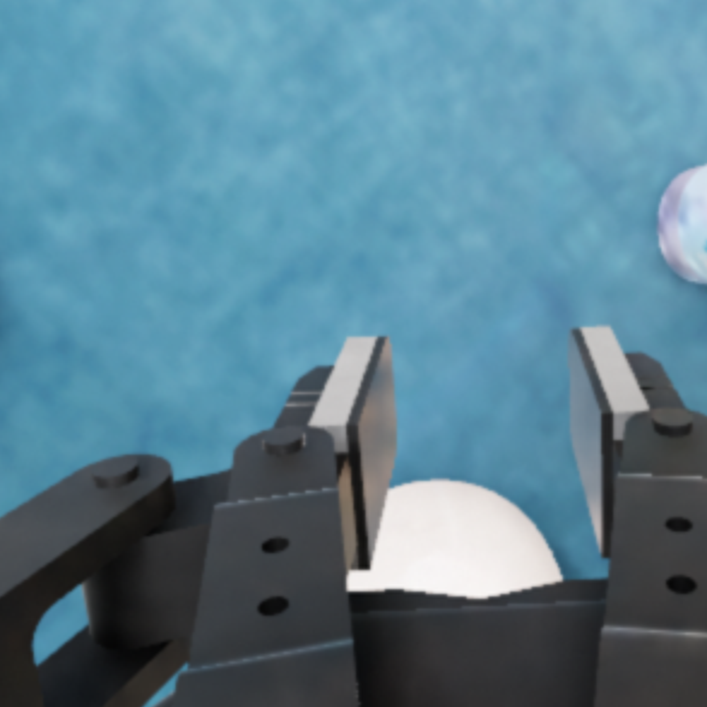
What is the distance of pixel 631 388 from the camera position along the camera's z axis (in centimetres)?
12.4

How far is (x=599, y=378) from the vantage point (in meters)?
0.128

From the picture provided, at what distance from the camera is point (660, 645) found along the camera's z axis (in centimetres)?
6.3

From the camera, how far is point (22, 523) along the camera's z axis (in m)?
0.106

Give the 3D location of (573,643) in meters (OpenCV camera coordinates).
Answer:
(0.019, 0.025, 0.078)

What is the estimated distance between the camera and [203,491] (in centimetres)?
11.9

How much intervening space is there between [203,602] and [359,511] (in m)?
0.049

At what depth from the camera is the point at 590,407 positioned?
0.129 meters

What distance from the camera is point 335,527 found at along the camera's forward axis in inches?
3.47

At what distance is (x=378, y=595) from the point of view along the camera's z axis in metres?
0.089

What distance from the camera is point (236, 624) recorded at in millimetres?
77

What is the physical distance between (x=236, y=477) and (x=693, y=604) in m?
0.056

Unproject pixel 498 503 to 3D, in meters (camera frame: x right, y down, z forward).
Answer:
(0.059, 0.059, 0.363)

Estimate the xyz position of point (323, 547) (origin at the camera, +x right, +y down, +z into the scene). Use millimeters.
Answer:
(-2, 17, 85)
